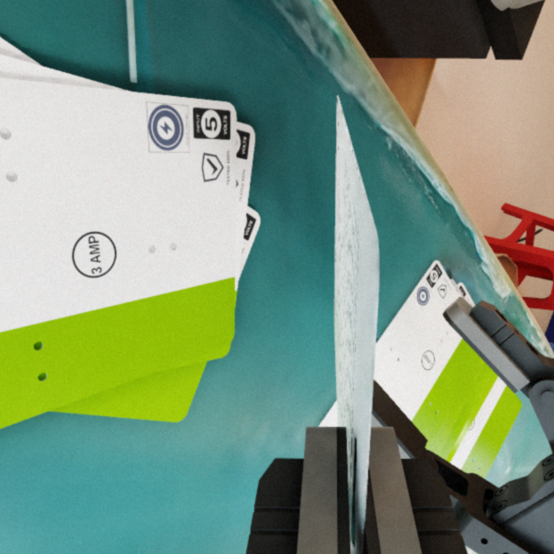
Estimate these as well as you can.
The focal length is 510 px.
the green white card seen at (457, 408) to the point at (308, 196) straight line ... 243 mm
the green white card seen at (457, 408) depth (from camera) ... 401 mm
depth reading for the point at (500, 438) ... 443 mm
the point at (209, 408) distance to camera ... 243 mm
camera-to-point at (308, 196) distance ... 263 mm
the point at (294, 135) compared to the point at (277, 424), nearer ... The point at (294, 135)
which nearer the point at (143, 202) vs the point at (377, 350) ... The point at (143, 202)
